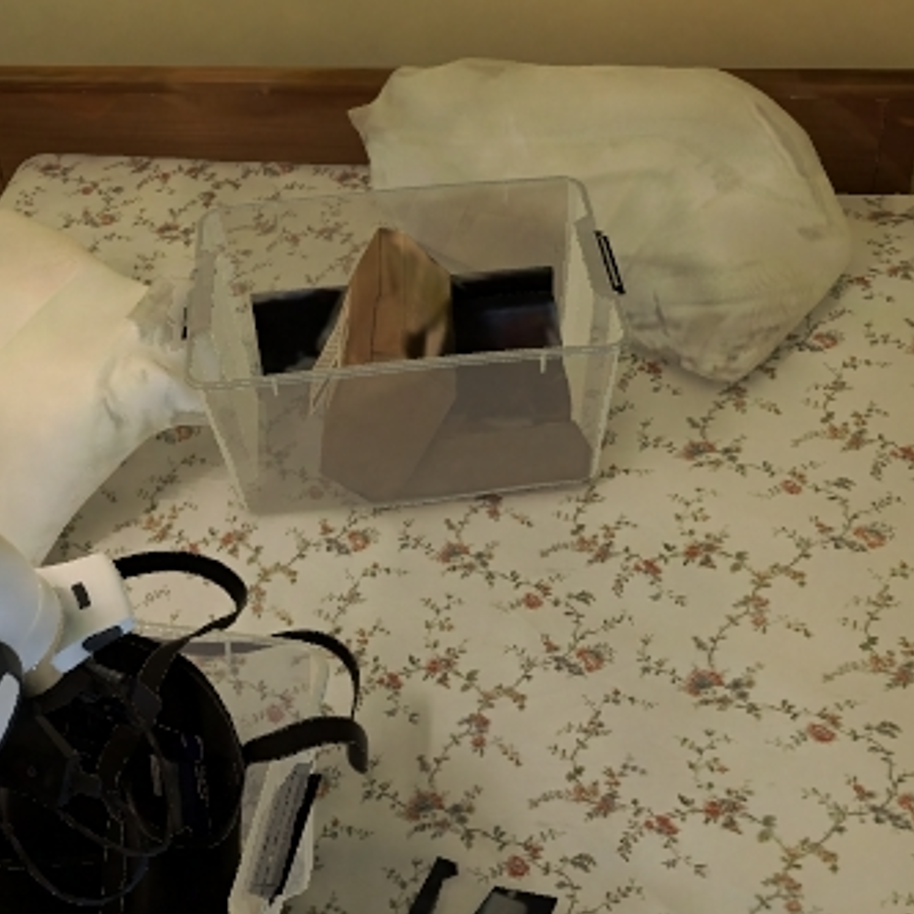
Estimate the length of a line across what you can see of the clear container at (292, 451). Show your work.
True span ≈ 54.5 cm
Edges: (184, 368), (628, 323)
Span in the image = √((628 - 184)² + (368 - 323)²) = 446 px
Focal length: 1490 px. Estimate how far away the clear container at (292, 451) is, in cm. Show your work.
Distance = focal length × true span / span in the image = 1490 × 54.5 / 446 = 182.1 cm
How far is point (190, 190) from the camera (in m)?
2.606
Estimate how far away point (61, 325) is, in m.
1.946
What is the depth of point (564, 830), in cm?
155.1
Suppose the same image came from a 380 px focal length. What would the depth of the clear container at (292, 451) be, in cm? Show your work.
Distance = focal length × true span / span in the image = 380 × 54.5 / 446 = 46.4 cm
